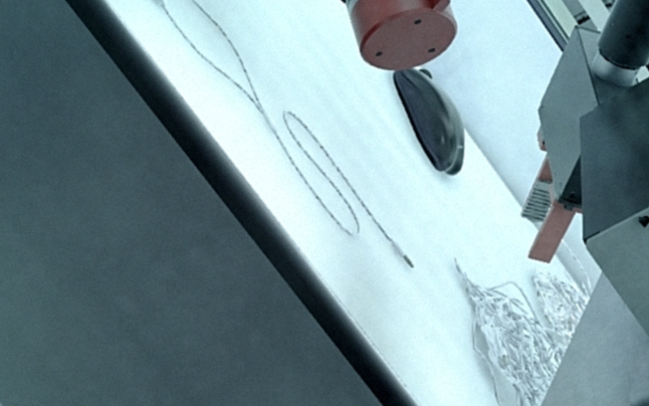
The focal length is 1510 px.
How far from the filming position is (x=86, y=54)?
63.51 inches

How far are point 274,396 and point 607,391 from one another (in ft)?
3.291

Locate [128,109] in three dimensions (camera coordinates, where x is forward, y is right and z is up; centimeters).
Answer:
(163.6, -21.4, 10.2)

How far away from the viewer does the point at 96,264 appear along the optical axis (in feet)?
5.690

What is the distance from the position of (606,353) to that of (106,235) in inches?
37.90

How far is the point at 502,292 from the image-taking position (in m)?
1.405

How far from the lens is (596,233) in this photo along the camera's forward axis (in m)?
0.775

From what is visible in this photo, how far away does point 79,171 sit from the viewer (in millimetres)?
1681

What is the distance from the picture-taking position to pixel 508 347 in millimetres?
1317

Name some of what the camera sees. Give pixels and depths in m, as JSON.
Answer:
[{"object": "earphone cable", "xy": [398, 250], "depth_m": 1.251}, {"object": "black computer mouse", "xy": [422, 110], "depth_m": 1.441}]

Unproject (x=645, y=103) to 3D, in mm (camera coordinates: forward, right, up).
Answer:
(868, 184, 57)

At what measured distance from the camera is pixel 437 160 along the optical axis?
1.434m

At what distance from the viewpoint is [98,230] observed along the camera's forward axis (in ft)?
5.620
